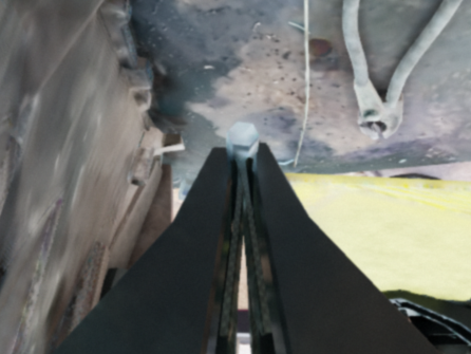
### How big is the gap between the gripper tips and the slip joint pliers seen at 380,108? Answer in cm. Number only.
30.1

